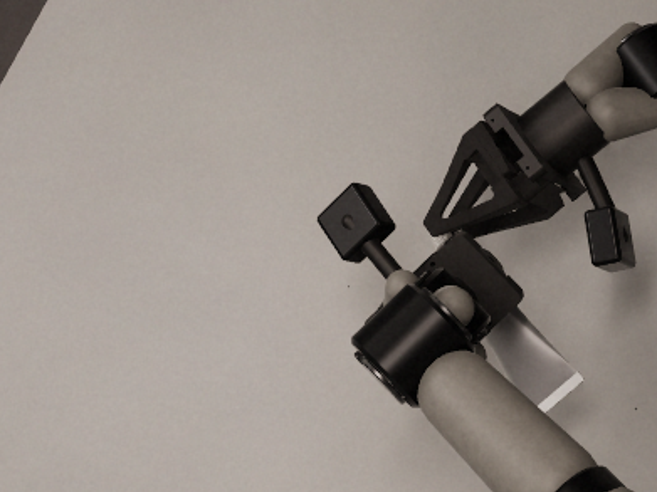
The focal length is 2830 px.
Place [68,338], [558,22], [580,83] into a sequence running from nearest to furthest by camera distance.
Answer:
[580,83]
[68,338]
[558,22]

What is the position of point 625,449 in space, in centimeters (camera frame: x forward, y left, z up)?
(212.4, -22.3, -15.3)

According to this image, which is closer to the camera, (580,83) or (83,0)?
(580,83)

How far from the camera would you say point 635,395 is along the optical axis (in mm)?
2150

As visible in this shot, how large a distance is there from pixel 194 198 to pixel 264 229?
6.5 cm

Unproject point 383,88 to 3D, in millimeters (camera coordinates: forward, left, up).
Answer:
(2324, -46, 130)

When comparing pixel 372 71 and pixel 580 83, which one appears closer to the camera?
pixel 580 83

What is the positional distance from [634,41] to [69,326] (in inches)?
19.67

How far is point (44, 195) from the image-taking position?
228.4cm

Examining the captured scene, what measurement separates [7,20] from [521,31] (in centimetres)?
123.4

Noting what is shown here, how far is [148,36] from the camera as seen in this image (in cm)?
236.8

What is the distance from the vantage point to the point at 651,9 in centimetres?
235.2

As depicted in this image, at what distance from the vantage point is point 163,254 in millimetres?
2246

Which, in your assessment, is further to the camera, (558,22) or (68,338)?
(558,22)

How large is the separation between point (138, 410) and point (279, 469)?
12.2 centimetres

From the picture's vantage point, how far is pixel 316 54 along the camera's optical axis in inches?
92.39

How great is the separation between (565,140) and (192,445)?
1.221ft

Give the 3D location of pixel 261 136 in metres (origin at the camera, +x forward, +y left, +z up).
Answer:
(2.304, 0.055, 0.089)

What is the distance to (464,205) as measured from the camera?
2.111 metres

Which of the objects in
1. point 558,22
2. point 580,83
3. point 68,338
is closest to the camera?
point 580,83

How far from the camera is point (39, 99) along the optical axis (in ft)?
7.671

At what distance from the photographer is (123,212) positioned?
2271mm

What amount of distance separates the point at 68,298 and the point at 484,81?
38.8cm
